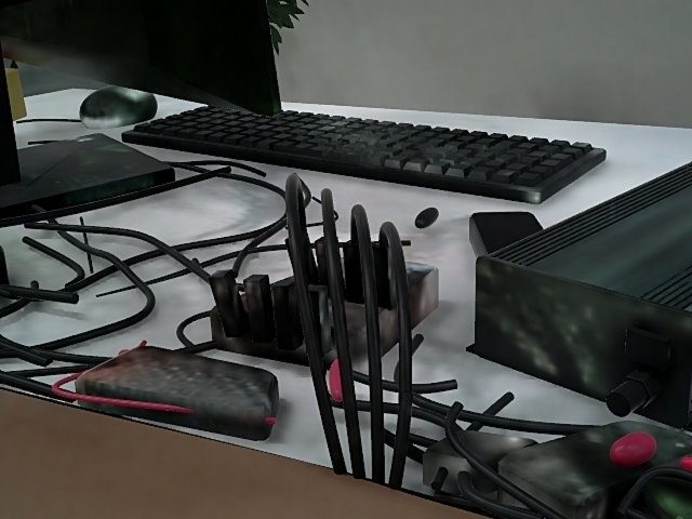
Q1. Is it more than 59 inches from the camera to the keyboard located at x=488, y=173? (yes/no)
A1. no

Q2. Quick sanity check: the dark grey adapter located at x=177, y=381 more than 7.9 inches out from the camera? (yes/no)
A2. yes

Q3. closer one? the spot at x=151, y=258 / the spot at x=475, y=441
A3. the spot at x=475, y=441

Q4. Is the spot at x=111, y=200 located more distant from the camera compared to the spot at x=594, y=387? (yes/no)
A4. yes

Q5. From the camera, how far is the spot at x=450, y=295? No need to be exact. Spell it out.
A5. twenty-three inches

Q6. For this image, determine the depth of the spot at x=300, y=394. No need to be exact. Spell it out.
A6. eighteen inches

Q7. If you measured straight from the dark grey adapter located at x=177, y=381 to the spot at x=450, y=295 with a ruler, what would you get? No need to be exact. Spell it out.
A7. eight inches

